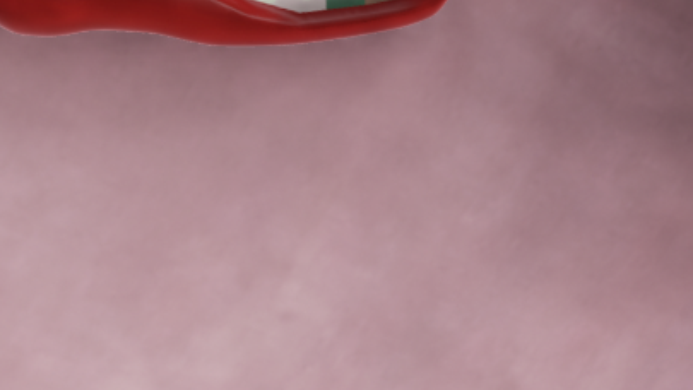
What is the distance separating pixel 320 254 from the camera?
1.463 ft

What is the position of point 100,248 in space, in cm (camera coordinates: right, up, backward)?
(-7.9, -1.7, -42.9)

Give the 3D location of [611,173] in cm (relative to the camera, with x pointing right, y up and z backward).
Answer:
(9.2, 0.7, -45.7)

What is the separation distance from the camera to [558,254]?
0.466 metres

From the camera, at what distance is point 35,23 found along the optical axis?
358 mm

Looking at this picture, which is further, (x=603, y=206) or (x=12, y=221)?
(x=603, y=206)

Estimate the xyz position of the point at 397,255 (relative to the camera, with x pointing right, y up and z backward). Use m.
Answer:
(0.018, -0.021, -0.452)

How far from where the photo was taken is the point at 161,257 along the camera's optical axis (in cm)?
43.4

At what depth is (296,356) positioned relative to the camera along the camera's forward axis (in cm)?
46.1

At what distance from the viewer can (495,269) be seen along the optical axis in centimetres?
46.3

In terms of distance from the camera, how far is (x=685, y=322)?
49.0cm

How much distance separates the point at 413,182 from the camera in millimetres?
442

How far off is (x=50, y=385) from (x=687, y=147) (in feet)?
0.761

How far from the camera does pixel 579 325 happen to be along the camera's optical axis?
48.0cm

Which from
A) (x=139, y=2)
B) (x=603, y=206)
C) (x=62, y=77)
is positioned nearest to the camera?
(x=139, y=2)

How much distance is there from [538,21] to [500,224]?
0.073 meters

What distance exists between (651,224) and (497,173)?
0.064 metres

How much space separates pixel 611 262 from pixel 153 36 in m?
0.183

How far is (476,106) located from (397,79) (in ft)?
0.096

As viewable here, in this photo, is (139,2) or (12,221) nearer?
(139,2)

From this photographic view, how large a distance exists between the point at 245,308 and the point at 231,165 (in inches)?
2.09

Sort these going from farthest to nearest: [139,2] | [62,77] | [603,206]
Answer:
[603,206]
[62,77]
[139,2]
